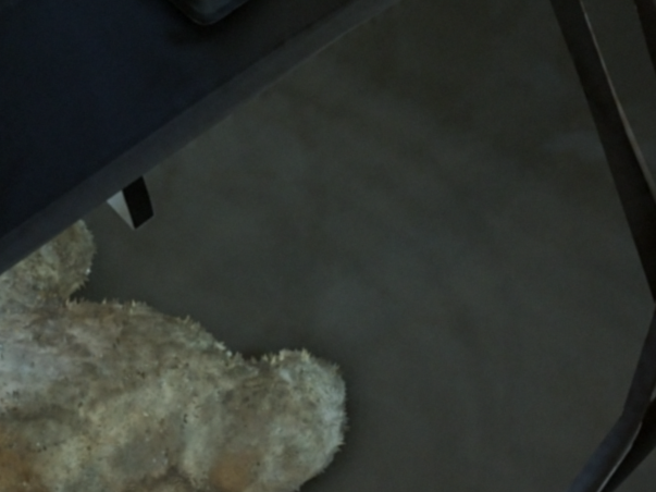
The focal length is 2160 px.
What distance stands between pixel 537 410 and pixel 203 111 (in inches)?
9.87

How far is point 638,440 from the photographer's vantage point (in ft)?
1.191

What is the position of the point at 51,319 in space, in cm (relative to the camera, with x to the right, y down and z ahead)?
(-7.6, 2.0, 59.2)

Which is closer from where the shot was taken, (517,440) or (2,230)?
(2,230)

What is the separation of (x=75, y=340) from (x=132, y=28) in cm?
19.9

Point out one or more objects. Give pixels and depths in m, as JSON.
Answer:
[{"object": "white plush toy", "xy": [73, 433], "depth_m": 0.565}]

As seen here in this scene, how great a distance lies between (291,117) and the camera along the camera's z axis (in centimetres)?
69.5

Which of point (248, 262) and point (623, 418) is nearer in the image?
point (623, 418)

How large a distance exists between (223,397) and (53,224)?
0.206 metres

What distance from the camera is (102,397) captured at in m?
0.571

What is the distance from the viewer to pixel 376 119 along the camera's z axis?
2.267 feet

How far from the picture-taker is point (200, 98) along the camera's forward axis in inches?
15.67

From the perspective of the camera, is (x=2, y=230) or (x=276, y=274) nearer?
(x=2, y=230)

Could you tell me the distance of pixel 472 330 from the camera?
64.6cm

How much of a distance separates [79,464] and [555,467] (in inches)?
5.47

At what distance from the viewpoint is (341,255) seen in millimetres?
665

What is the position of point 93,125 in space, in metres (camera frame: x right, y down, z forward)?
(-0.043, -0.022, 0.393)

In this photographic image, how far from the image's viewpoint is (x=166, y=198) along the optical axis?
0.684 metres
